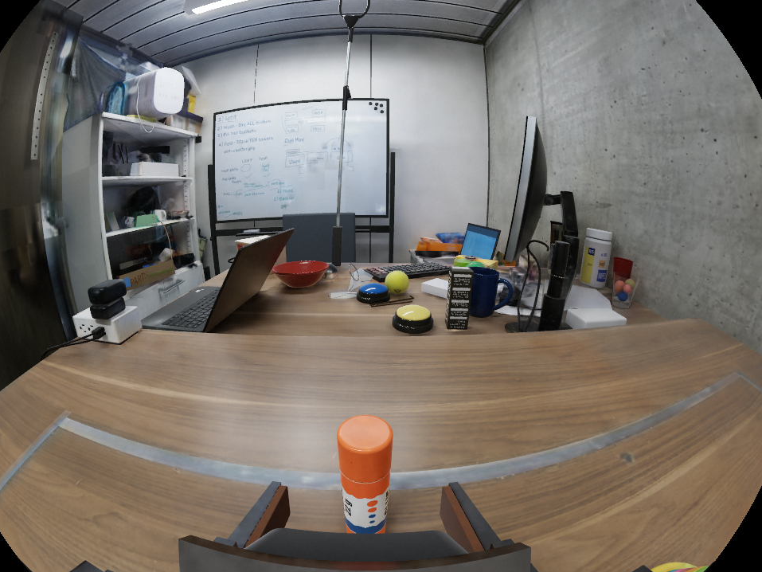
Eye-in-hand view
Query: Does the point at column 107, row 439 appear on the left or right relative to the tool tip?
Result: left
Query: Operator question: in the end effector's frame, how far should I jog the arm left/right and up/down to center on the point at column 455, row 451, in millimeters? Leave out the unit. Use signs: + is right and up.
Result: 80, -41
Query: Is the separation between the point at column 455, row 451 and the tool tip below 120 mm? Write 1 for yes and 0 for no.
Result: 0
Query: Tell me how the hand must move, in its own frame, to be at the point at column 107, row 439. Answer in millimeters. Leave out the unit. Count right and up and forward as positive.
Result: -270, -56, 112
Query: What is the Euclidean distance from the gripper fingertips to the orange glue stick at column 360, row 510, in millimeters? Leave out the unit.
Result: 52
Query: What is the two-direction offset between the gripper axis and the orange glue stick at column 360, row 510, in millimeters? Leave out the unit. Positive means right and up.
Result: -3, -32
